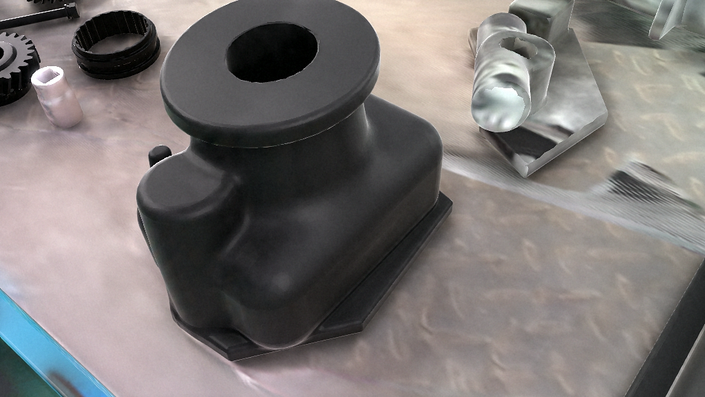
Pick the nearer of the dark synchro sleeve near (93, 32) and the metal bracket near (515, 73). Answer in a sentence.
The metal bracket is closer.
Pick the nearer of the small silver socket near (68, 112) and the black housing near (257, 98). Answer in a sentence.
The black housing is closer.
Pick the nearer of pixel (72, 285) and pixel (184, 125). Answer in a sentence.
Pixel (184, 125) is closer.
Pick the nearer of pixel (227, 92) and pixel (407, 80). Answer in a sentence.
Pixel (227, 92) is closer.
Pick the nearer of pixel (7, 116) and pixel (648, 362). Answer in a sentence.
Pixel (648, 362) is closer.
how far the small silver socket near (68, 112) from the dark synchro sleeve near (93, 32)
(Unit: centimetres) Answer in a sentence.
I'd say 10.1 cm.
